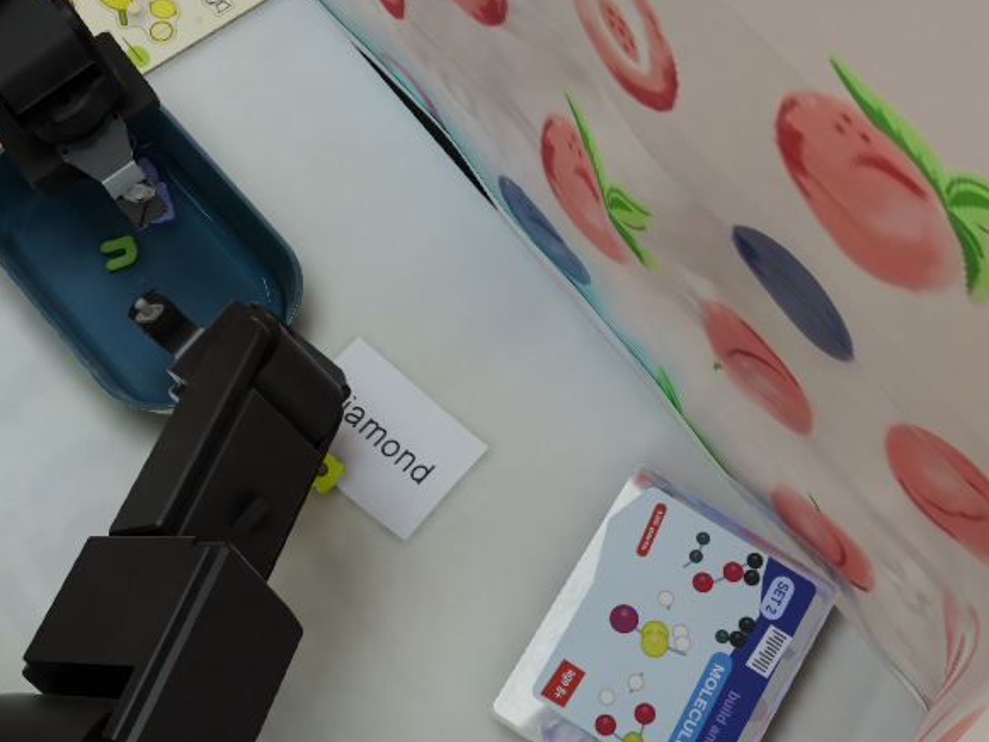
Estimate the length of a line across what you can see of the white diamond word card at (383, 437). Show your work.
Actual span: about 9.0 cm
Endpoints: (340, 488), (422, 392)
Span in pixels = sqrt((422 - 340)^2 + (488 - 392)^2) = 126 px
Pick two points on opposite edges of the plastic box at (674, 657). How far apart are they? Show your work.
Actual span: about 15.9 cm
Endpoints: (561, 589), (773, 716)
Span in pixels = sqrt((773 - 561)^2 + (716 - 589)^2) = 247 px
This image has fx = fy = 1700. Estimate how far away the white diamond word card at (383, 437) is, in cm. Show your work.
Distance from the camera = focal length * actual span / span in pixels = 1700 * 9.0 / 126 = 121.4 cm
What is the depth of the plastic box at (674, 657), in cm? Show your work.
Distance from the camera = focal length * actual span / span in pixels = 1700 * 15.9 / 247 = 109.4 cm
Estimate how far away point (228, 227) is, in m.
1.253
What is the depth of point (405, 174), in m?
1.280
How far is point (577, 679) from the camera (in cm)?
110.5
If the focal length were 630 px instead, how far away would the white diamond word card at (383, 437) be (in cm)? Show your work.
Distance from the camera = focal length * actual span / span in pixels = 630 * 9.0 / 126 = 45.0 cm
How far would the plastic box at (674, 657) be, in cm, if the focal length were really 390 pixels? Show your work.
Distance from the camera = focal length * actual span / span in pixels = 390 * 15.9 / 247 = 25.1 cm
